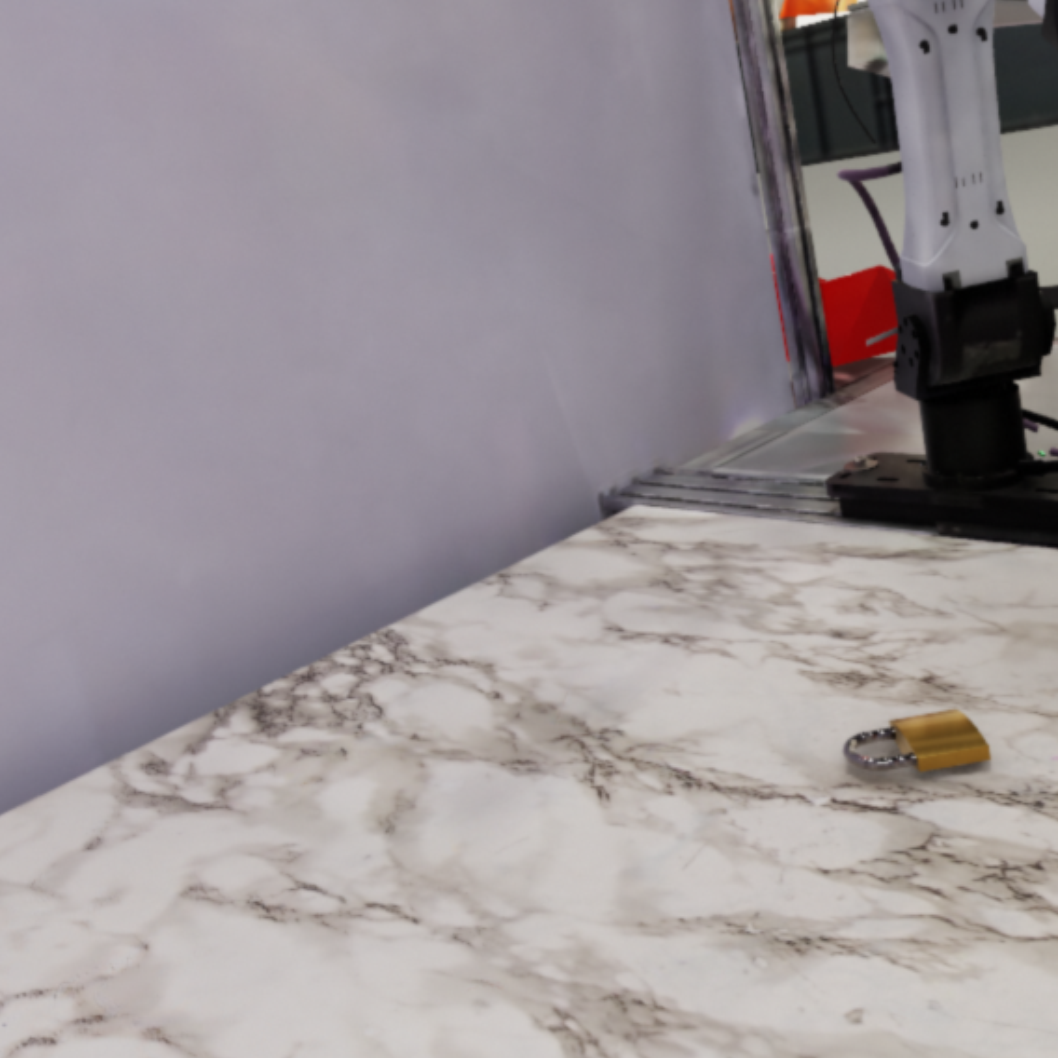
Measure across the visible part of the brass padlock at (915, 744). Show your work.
Physical size ~ 5.9 cm
Edges: (843, 757), (979, 733)
Size in the image = sqrt((979 - 843)**2 + (757 - 733)**2) = 138 px
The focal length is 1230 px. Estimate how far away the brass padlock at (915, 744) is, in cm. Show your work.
Distance = focal length * physical size / size in the image = 1230 * 5.9 / 138 = 52.6 cm
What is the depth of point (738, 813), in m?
0.538
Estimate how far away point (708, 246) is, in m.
1.152
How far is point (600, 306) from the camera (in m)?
1.058
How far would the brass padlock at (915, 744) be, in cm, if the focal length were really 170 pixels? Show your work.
Distance = focal length * physical size / size in the image = 170 * 5.9 / 138 = 7.3 cm
